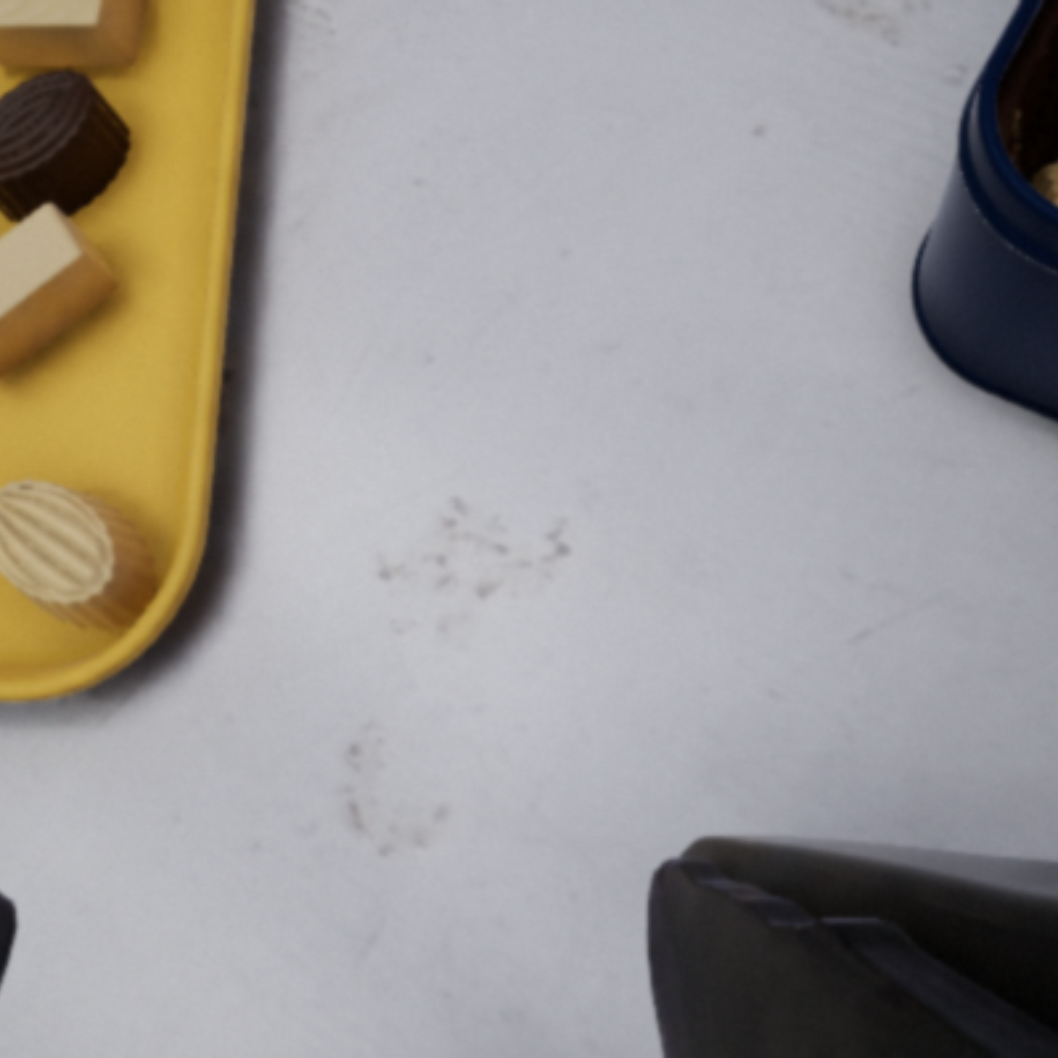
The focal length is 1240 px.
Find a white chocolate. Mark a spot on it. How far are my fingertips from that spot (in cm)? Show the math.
Where the fingertips would meet: at (321, 816), depth ≈ 9.5 cm
White chocolate: at (93, 559), depth ≈ 23.6 cm
Forward = object depth - fingertip depth = 23.6 - 9.5 = 14.1 cm
Right of the fingertips ≈ -5.9 cm
Down from the fingertips ≈ -1.6 cm
Straight-line distance = √(forward² + right² + down²) = √(14.1² + (-5.9)² + (-1.6)²) = 15.4 cm
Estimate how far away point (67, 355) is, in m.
0.269
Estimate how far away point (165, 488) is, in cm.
25.6
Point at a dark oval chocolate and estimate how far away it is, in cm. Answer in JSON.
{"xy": [38, 141], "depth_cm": 26.3}
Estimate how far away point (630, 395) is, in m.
0.245
